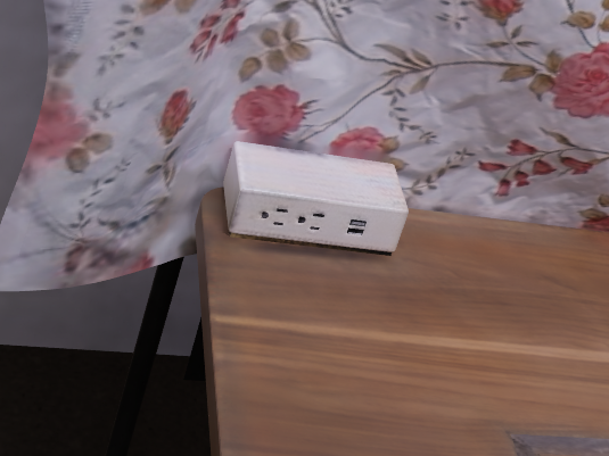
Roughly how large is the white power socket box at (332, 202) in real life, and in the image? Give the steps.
Real span ≈ 14.9 cm
Endpoints: (224, 187), (407, 213)
Apparent span = sqrt((407 - 224)^2 + (213 - 187)^2) = 185 px
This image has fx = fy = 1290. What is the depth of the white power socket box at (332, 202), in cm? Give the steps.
Distance = focal length * real span / apparent span = 1290 * 14.9 / 185 = 103.9 cm
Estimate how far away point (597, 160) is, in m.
1.118
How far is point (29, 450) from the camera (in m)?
1.878
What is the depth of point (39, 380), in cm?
199.9
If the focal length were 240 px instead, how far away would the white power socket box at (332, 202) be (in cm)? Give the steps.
Distance = focal length * real span / apparent span = 240 * 14.9 / 185 = 19.3 cm
